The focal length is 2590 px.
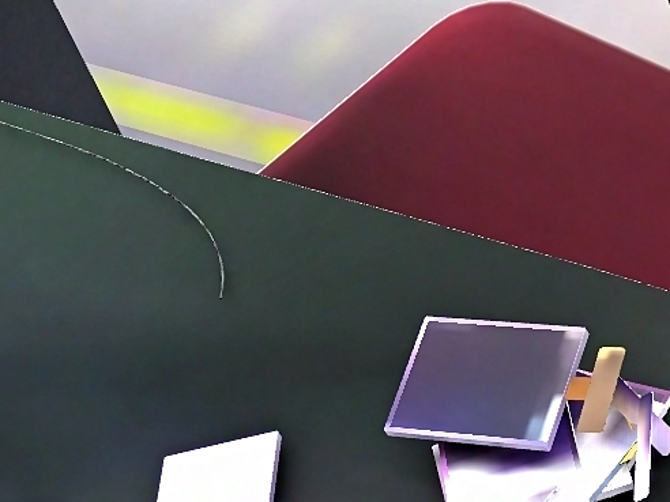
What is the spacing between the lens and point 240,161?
6.723 ft

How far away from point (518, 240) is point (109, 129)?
265 mm

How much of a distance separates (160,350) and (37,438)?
43 mm

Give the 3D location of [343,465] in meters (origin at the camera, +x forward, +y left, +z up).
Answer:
(0.681, -0.002, -0.057)

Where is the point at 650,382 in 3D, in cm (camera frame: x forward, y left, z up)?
(66.6, -8.1, -3.4)

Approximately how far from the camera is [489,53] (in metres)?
1.27

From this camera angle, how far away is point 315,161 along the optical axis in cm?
125.8

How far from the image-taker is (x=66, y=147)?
820 millimetres

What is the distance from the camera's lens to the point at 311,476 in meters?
0.68

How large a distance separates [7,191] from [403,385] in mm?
209

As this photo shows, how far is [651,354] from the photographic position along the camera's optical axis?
2.209 feet

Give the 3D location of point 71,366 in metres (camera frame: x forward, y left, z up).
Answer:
(0.744, 0.076, -0.033)

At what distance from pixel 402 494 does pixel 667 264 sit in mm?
483

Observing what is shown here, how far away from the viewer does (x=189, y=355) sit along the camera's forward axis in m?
0.73

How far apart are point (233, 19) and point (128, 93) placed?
111mm

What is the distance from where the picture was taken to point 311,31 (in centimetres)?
214.1

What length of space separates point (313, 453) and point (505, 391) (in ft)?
0.24

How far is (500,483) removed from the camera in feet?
2.08
